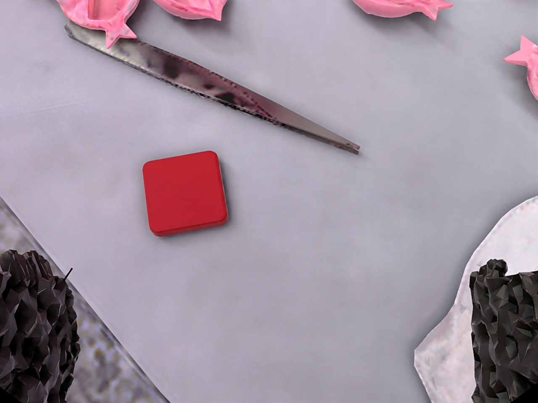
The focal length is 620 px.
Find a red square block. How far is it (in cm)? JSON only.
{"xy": [192, 188], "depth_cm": 20.2}
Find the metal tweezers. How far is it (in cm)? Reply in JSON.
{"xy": [238, 98], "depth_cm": 21.5}
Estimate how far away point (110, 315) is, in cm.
19.6
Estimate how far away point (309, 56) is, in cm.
22.6
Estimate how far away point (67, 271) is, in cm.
20.1
